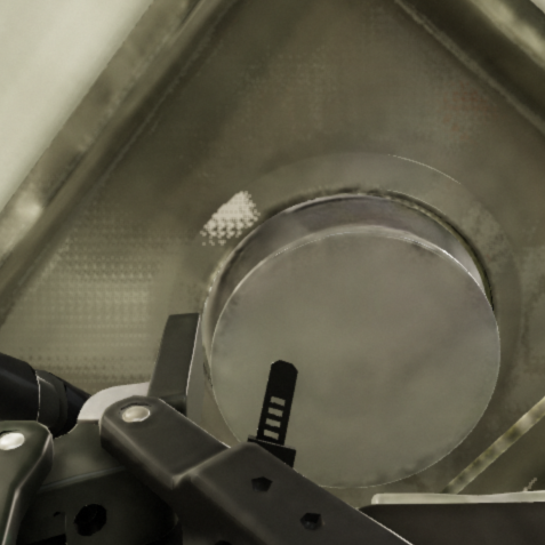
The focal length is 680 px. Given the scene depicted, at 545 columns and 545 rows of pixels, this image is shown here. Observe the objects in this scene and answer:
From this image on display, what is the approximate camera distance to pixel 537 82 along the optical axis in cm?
19.6

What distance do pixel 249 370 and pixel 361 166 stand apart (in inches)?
2.81

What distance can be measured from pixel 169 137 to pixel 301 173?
43mm

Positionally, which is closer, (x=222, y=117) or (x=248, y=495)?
(x=248, y=495)

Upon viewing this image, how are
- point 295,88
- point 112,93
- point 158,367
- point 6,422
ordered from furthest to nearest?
1. point 295,88
2. point 112,93
3. point 158,367
4. point 6,422

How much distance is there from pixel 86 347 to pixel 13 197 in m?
0.07

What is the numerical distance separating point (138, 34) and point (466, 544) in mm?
145

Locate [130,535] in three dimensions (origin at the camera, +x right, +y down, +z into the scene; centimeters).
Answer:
(-2.3, 4.2, 11.2)

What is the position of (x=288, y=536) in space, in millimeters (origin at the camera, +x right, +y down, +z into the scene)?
(2, 30, 81)

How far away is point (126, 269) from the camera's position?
0.23 meters

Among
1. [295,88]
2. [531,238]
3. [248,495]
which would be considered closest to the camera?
[248,495]

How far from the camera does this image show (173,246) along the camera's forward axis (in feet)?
0.73

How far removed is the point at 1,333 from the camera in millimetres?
233

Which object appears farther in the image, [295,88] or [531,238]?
[531,238]

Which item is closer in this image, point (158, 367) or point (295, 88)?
point (158, 367)

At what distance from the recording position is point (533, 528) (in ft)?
0.30

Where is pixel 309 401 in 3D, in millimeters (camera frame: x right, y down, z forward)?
(11, 38, 209)

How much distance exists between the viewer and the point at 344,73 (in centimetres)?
20.5

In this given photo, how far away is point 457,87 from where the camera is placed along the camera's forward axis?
0.21 metres

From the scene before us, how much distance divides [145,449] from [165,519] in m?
0.02

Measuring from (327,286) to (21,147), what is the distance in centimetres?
9.5

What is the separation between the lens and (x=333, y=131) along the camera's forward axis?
0.694ft

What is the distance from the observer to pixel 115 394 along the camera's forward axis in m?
0.13
